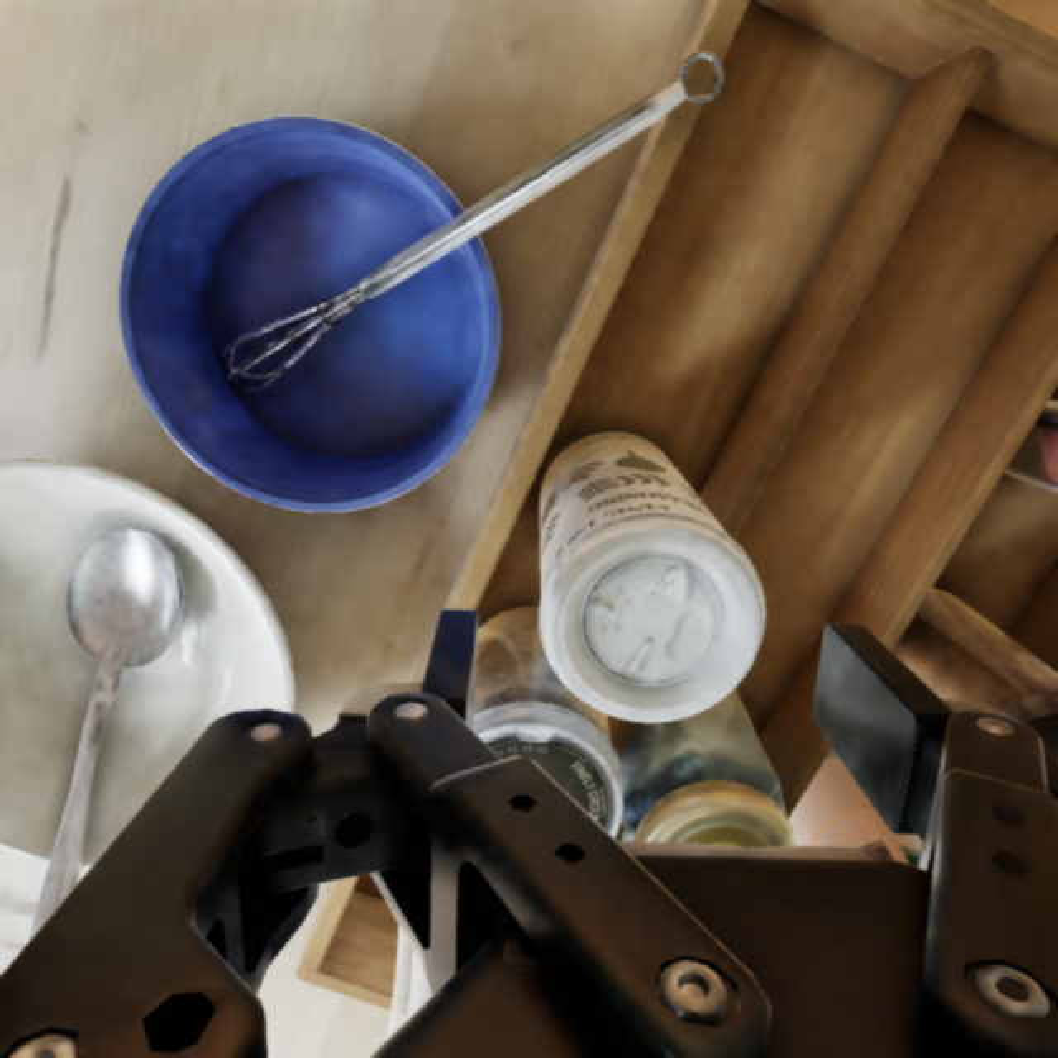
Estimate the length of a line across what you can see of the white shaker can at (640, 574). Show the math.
Real size ≈ 4.7 cm
Opposite edges: (540, 576), (756, 573)
Apparent size = √((756 − 540)² + (576 − 573)²) = 216 px
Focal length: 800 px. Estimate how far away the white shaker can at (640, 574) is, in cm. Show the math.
Distance from the camera = focal length × real size / apparent size = 800 × 4.7 / 216 = 17.4 cm
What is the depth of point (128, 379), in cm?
27.9
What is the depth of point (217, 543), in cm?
24.0
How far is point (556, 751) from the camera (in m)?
0.213
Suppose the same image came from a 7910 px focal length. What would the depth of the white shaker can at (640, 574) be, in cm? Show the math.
Distance from the camera = focal length × real size / apparent size = 7910 × 4.7 / 216 = 172.1 cm
